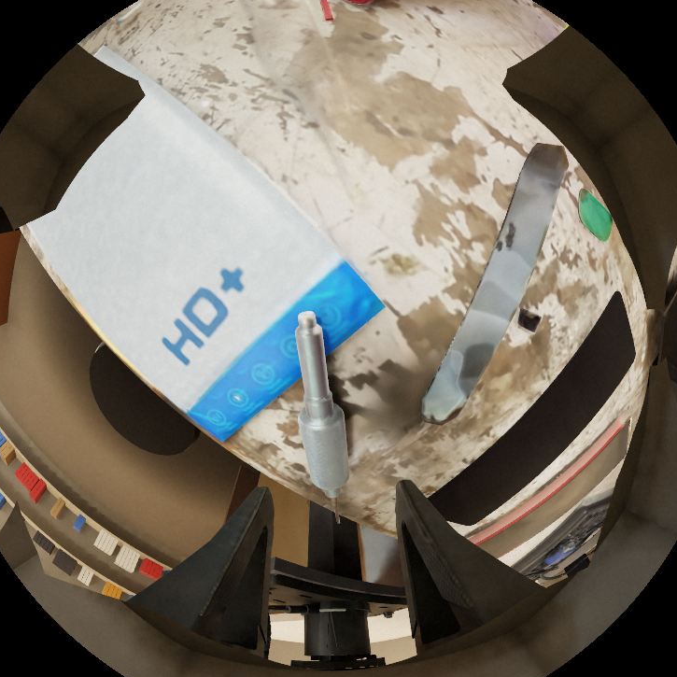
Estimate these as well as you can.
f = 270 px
is the grey screwdriver at pixel (326, 455) behind the flat black rectangle at pixel (521, 448) depth-wise
=> No.
Quick one: depth of the metal blade at pixel (550, 170) in centimetres?
=> Roughly 6.7 cm.
what is distance of the dark phone at pixel (596, 461) to the camera
[centimetres]
=> Roughly 12.9 cm from the viewpoint.
Camera-to-small green slab at pixel (591, 214) range in centimetres?
=> Somewhere near 7.3 cm.
Which is nearer in depth, the spot at pixel (324, 598) or the spot at pixel (70, 199)?
=> The spot at pixel (70, 199), I think.
I'd like the distance from the camera to the spot at pixel (514, 187). [centimetres]
=> Roughly 7.3 cm.
Could you estimate how much farther the spot at pixel (405, 454) is from the camera than the spot at pixel (258, 514) in centimetres?
=> Depth difference is 4.6 cm.
